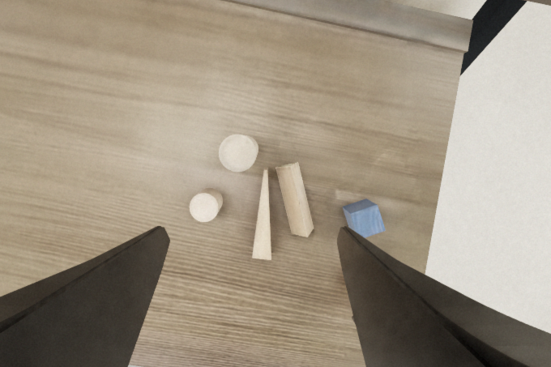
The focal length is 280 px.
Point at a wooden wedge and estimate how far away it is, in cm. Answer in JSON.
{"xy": [262, 230], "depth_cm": 27.9}
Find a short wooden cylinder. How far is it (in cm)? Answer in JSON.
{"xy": [207, 212], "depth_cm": 27.5}
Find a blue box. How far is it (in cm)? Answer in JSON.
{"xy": [357, 212], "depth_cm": 27.9}
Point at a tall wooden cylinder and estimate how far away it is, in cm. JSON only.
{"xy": [237, 159], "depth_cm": 21.4}
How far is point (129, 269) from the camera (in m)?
0.088
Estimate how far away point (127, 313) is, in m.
0.089
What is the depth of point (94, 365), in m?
0.073
